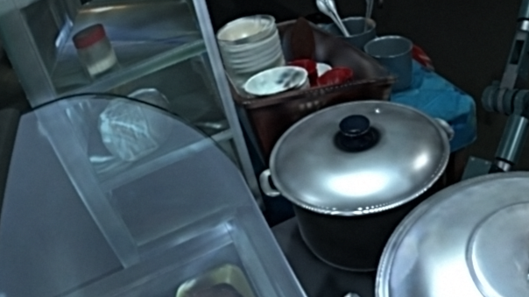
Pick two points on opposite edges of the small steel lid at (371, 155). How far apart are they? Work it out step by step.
Physical span ≈ 33.8 cm
Edge pixels: (269, 172), (449, 143)
Span in pixels = sqrt((449 - 269)^2 + (172 - 143)^2) = 182 px
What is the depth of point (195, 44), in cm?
76.3
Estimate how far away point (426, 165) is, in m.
0.800
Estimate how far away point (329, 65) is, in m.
1.316
